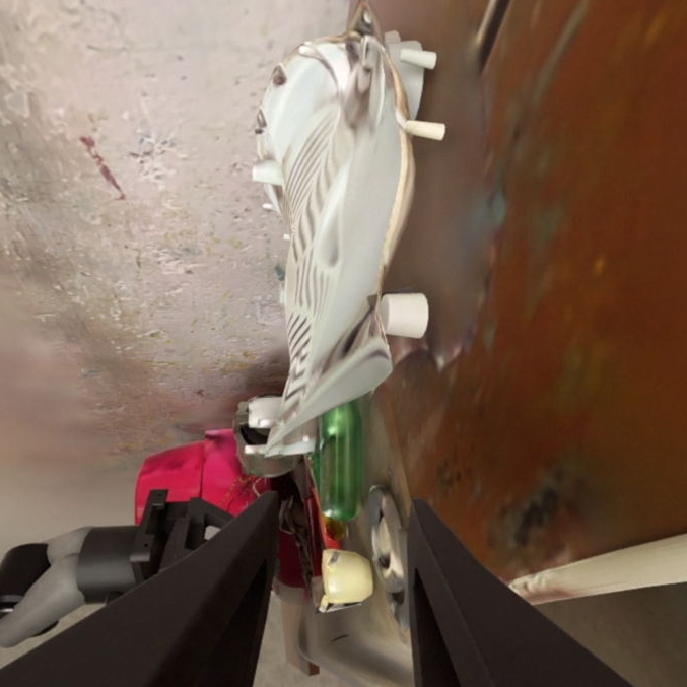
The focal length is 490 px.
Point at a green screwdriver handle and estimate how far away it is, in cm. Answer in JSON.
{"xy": [337, 472], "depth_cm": 35.6}
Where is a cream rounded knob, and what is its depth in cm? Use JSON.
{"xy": [355, 584], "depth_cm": 36.1}
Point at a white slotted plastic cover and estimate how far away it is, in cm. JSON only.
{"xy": [359, 81], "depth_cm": 27.0}
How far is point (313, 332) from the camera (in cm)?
27.4
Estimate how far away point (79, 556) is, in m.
0.362
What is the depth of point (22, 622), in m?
0.355
